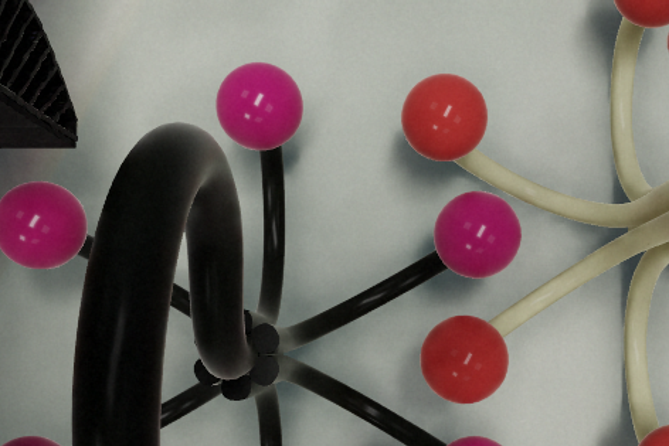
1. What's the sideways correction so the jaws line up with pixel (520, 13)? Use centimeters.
right 10.9
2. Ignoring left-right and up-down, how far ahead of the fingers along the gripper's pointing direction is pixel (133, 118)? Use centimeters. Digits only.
3.6
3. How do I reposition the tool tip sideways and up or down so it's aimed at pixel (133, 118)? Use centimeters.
right 0.7, up 6.2
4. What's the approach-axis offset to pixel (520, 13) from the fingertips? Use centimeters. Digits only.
4.6
